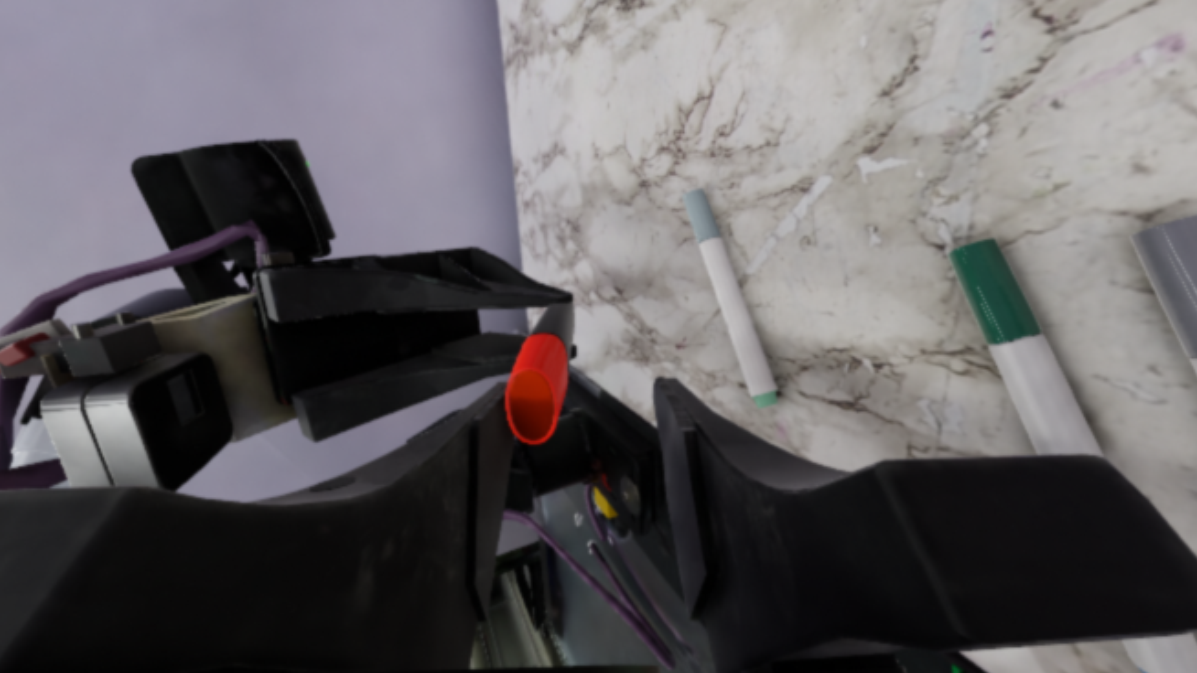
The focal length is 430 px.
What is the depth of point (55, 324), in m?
0.145
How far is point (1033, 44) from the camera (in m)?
0.117
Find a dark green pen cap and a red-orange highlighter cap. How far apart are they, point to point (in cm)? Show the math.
Dark green pen cap: at (991, 286), depth ≈ 12.4 cm
Red-orange highlighter cap: at (542, 403), depth ≈ 12.7 cm
Difference in the image plane ≈ 13.6 cm
Depth difference = 12.7 - 12.4 = 0.3 cm
Total distance = √(difference in the image plane² + depth difference²) = √(13.6² + 0.3²) = 13.6 cm
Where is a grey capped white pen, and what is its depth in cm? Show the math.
Location: (749, 366)
Edge pixels: (707, 239), (768, 405)
Size in the image = √((768 - 707)² + (405 - 239)²) = 177 px
True size ≈ 9.2 cm
Distance = focal length · true size / size in the image = 430 · 9.2 / 177 = 22.4 cm
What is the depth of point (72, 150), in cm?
42.5
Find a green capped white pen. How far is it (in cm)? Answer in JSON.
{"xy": [1027, 357], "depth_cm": 12.0}
